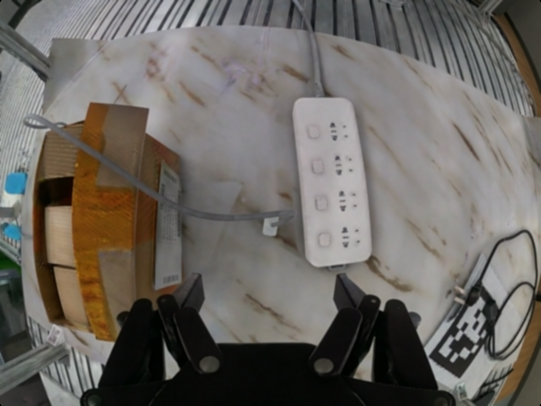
Q: What distance is the grey cord at pixel column 203, row 215 from the camera at?
A. 14.6 cm
B. 7.2 cm
A: A
Q: What's the depth to the white power strip at pixel column 345, row 184?
A. 102.5 cm
B. 25.7 cm
C. 40.8 cm
D. 64.7 cm
A: B
Q: How far away does the surface at column 333, row 226 sit from the point where this was shot?
A. 7.1 cm
B. 16.6 cm
C. 25.3 cm
D. 10.9 cm
A: C
Q: Compare the depth of the surface at column 38, row 303 and the black power cord at pixel column 469, row 300; which is closer to the camera?
A. the surface at column 38, row 303
B. the black power cord at pixel column 469, row 300
A: B
Q: Depth of the surface at column 328, row 169 from the viewer?
A. 98.1 cm
B. 50.4 cm
C. 25.9 cm
D. 191.0 cm
A: C
Q: Need depth of the surface at column 206, row 130 from the camera.
A. 29.3 cm
B. 65.4 cm
C. 43.7 cm
A: A
Q: From the camera, how far is the surface at column 236, row 198?
A. 10.3 cm
B. 17.1 cm
C. 28.5 cm
D. 6.2 cm
A: C
